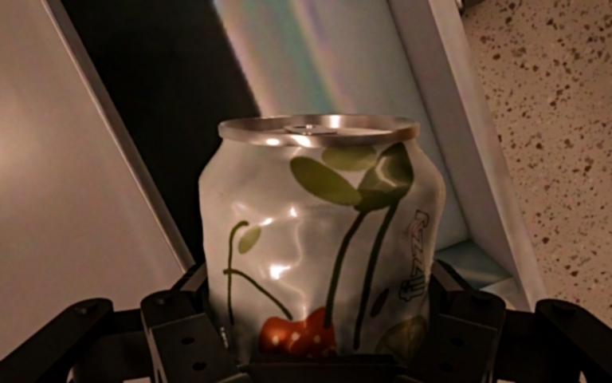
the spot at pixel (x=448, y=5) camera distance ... 285 mm.
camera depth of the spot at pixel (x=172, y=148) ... 429 mm.
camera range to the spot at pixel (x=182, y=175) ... 435 mm.
